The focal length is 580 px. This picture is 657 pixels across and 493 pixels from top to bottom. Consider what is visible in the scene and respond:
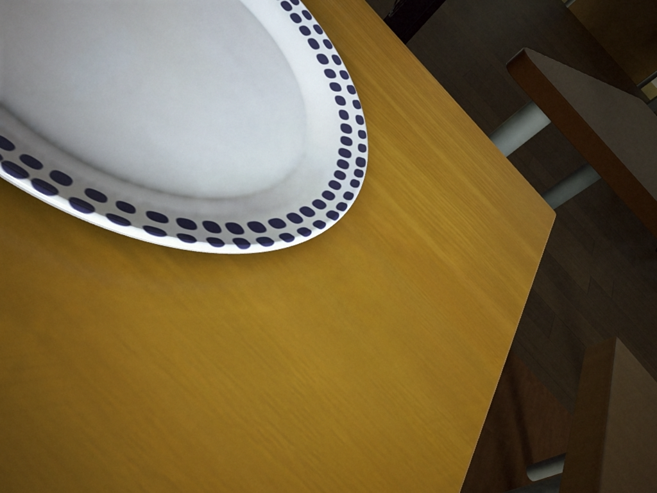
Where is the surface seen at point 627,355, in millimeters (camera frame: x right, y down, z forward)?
(234, 86, 452)

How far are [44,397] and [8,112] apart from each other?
0.113 m

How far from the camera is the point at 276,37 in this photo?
0.373 meters

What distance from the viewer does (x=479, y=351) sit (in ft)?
1.106

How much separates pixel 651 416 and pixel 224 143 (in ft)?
1.196

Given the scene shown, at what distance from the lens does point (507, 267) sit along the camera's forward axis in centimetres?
40.9

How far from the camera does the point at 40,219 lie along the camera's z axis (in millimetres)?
214

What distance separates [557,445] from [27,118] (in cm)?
170.3

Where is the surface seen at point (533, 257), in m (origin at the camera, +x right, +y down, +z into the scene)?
(0.157, 0.008, 0.442)

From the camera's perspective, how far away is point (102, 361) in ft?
0.658

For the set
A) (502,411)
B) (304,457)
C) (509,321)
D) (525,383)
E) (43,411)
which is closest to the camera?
(43,411)

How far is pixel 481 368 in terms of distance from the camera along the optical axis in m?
0.330

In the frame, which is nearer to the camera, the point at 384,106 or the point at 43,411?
the point at 43,411

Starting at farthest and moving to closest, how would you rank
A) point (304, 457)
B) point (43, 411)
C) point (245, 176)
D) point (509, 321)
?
1. point (509, 321)
2. point (245, 176)
3. point (304, 457)
4. point (43, 411)

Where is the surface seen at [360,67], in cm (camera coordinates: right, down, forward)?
(2.4, -13.4, 43.1)

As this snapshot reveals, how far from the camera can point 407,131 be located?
16.70 inches

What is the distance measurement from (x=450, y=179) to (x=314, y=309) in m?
0.197

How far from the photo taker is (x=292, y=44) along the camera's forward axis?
374mm

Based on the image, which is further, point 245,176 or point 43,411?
point 245,176

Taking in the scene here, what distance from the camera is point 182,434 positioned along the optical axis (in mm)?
204

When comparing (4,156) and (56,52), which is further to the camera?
(56,52)

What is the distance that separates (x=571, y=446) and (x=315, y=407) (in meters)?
0.231

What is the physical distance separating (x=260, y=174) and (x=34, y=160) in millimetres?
113
